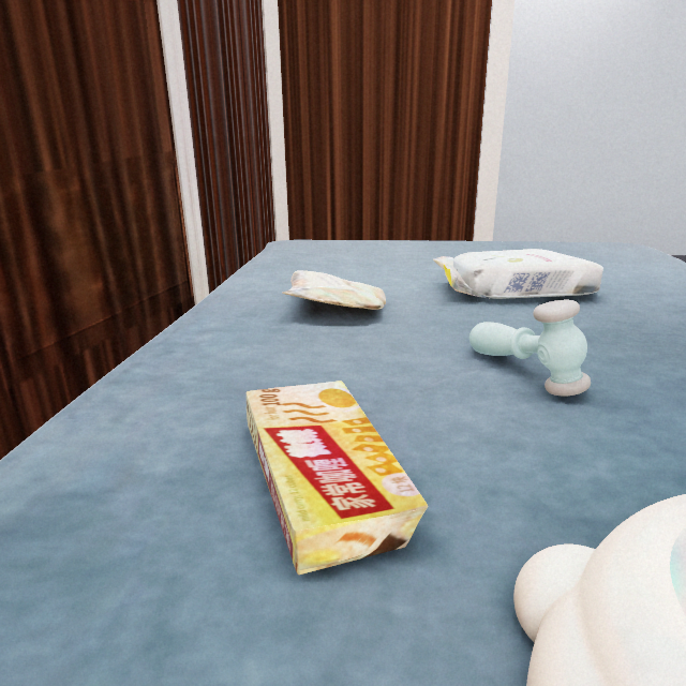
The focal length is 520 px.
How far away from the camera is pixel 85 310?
3.228ft

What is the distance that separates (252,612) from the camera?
23.1 cm

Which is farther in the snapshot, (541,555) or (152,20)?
(152,20)

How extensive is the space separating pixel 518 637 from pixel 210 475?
19.2cm

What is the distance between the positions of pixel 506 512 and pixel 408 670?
0.112m

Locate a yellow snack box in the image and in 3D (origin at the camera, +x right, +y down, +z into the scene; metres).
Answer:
[307, 478], at (-0.019, 0.072, 0.278)

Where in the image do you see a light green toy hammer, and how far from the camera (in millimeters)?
[552,352], 398 millimeters

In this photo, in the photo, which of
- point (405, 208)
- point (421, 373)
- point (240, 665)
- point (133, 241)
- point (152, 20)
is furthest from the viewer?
point (405, 208)

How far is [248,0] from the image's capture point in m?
1.267

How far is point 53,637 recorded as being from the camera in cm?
22.0

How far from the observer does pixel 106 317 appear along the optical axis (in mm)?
1003

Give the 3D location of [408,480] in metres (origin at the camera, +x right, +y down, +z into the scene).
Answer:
(0.035, 0.072, 0.274)

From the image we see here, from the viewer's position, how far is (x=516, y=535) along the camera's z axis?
0.273 m

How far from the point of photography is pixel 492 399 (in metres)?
0.414

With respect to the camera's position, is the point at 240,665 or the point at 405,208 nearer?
the point at 240,665

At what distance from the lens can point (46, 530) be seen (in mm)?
281

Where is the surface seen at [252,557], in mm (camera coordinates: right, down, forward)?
(-45, 107, 260)

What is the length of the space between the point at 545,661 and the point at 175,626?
149 millimetres

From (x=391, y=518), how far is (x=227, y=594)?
0.273ft
